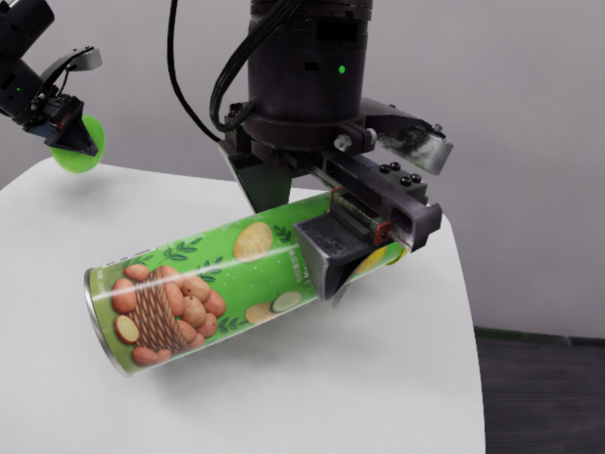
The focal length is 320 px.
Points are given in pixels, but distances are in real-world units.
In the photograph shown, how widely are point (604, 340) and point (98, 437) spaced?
1569mm

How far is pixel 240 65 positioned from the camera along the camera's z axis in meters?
0.107

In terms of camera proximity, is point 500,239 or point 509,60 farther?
point 500,239

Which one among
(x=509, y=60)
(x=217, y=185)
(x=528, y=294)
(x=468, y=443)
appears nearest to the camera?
(x=468, y=443)

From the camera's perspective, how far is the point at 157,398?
18.2 cm

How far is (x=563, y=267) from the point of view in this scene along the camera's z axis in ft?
2.341

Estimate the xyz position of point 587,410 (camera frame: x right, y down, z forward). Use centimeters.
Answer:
(100.6, 64.8, 66.0)

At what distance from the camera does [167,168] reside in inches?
33.49

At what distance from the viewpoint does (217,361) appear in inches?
8.35

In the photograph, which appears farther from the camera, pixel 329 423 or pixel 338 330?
pixel 338 330

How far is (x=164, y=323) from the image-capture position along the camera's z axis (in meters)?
0.144

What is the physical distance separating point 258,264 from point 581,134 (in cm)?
77.2

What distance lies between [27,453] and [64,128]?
1.002 ft

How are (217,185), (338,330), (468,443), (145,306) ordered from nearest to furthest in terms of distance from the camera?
(145,306) → (468,443) → (338,330) → (217,185)

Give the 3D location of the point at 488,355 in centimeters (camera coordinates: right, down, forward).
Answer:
(63.4, 44.0, 89.8)

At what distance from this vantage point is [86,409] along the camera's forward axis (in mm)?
164

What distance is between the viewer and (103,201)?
36.6 centimetres

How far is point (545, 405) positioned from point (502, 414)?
19.1 cm

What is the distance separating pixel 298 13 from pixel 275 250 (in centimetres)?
12.0

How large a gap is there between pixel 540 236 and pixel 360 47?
2.733 feet

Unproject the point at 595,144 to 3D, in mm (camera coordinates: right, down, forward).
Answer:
(684, -192, 500)

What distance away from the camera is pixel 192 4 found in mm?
556

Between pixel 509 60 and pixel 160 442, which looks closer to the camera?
pixel 160 442
